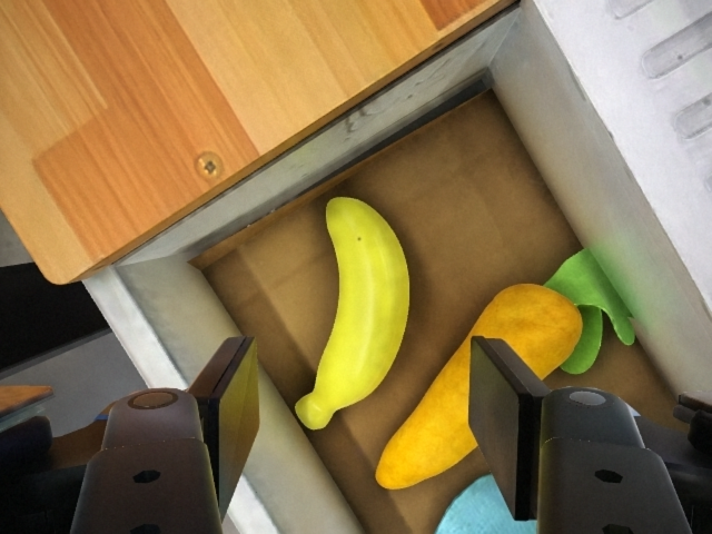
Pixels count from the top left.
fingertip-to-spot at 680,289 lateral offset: Right: 99 mm.
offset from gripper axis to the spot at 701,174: Right: 91 mm, then up: 48 mm.
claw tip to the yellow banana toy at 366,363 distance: 92 mm.
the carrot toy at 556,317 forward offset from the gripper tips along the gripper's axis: 87 mm.
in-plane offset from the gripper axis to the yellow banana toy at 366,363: Right: 2 mm, then down: 24 mm.
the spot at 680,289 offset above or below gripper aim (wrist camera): Up: 12 mm.
